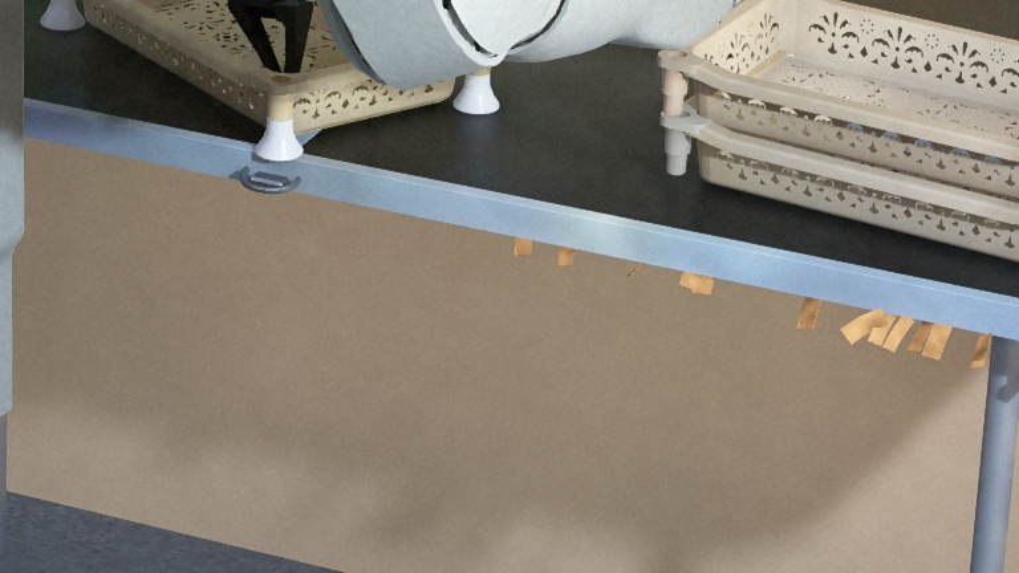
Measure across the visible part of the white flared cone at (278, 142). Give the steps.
Real size ≈ 2.8 cm
Edge pixels: (278, 160), (280, 120)
Size in pixels = √((280 - 278)² + (160 - 120)²) = 40 px
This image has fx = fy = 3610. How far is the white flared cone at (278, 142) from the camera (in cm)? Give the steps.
Distance from the camera = focal length × real size / size in pixels = 3610 × 2.8 / 40 = 252.7 cm
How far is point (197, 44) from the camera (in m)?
2.59
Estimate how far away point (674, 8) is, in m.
2.26
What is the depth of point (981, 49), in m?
2.57
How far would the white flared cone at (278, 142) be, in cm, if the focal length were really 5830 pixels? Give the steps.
Distance from the camera = focal length × real size / size in pixels = 5830 × 2.8 / 40 = 408.1 cm
